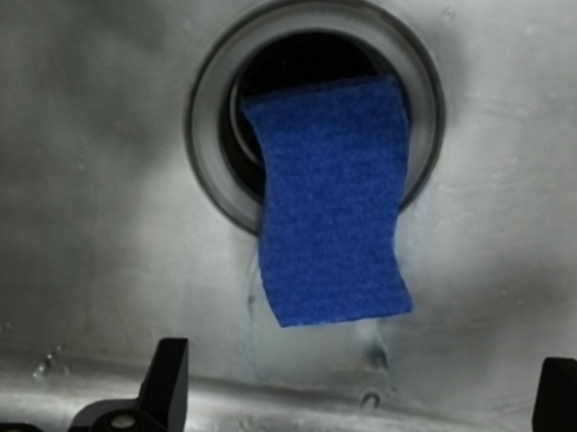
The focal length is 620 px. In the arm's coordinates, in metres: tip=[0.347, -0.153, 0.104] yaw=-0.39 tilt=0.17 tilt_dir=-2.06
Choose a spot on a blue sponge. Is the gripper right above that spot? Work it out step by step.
Blue sponge: pixel (304, 147)
Where the gripper would land: (321, 192)
Gap right in the picture ≈ -0.009 m
Gap up in the picture ≈ 0.020 m
Picture right, in the arm's axes = (cos(yaw), sin(yaw)) = (cos(-0.39), sin(-0.39)) = (0.925, -0.380)
Picture up, in the arm's axes = (-sin(yaw), cos(yaw)) = (0.380, 0.925)
Move = gap right × picture right + gap up × picture up = -0.009 × (0.925, -0.380) + 0.020 × (0.380, 0.925) = (-0.001, 0.022) m
New position = tip + move = (0.347, -0.153) + (-0.001, 0.022) = (0.346, -0.131) m
Distance to move = √((-0.001)² + 0.022²) = 0.022 m
Lined up (within 0.02 m)? 0.022 ≥ 0.02, so no
